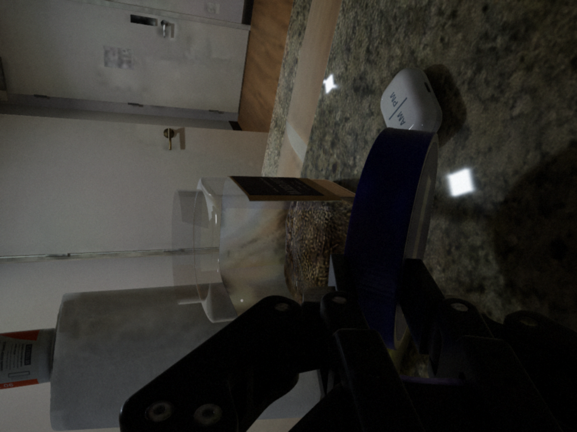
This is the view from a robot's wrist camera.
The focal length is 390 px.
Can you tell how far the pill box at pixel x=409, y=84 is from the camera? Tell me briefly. The range from the camera to the pill box at pixel x=409, y=84 is 281 millimetres.
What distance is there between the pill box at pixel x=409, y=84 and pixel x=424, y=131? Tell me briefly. The pill box at pixel x=409, y=84 and pixel x=424, y=131 sit about 111 millimetres from each other.
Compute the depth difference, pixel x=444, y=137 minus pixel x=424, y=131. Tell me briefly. From the camera, pixel x=444, y=137 is more distant than pixel x=424, y=131 by 91 millimetres.
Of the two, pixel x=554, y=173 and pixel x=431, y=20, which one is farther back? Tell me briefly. Between pixel x=554, y=173 and pixel x=431, y=20, the more distant from the lens is pixel x=431, y=20.
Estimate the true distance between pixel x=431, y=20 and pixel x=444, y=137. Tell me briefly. Pixel x=431, y=20 and pixel x=444, y=137 are 89 millimetres apart.
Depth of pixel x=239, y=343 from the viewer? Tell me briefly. The camera is separated from pixel x=239, y=343 by 100 millimetres.
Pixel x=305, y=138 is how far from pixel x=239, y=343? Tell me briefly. A string stretched from pixel x=239, y=343 to pixel x=305, y=138 would measure 644 millimetres.
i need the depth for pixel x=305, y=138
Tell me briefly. The depth of pixel x=305, y=138 is 718 millimetres.
